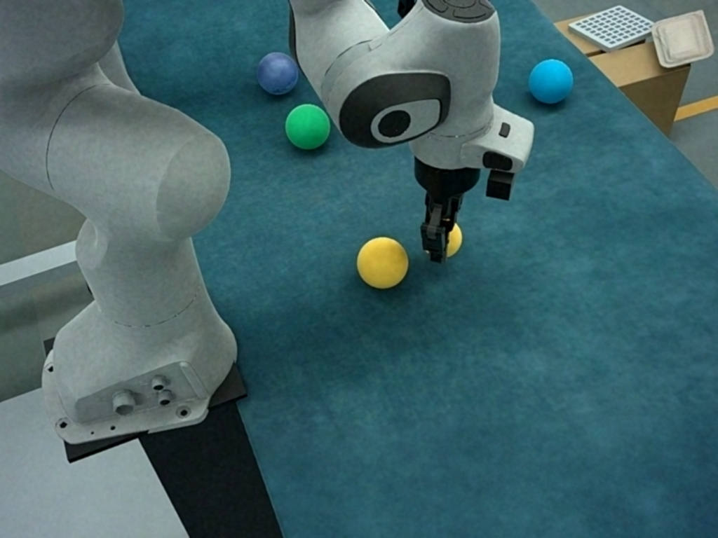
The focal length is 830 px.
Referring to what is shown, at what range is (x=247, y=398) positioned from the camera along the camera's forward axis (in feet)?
3.070

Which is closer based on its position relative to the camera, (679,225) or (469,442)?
(469,442)

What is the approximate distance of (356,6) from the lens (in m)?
0.815

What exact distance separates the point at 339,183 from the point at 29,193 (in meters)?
1.353

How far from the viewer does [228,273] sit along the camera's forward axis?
1.055 m

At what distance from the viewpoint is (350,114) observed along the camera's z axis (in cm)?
76.4

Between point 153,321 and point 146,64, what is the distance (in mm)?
661

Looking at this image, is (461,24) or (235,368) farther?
(235,368)

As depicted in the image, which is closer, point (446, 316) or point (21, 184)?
point (446, 316)

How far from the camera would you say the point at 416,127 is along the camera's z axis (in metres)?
0.787

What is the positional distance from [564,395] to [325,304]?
0.993ft

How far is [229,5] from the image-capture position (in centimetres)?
144.4

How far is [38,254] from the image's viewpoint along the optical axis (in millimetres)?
1831

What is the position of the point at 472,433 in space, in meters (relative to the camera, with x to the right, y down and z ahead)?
(0.123, 0.179, 0.895)

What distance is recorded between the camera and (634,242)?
41.70 inches

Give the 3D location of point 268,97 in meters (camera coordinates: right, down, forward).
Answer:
(-0.139, -0.266, 1.278)

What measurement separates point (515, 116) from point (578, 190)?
279 mm
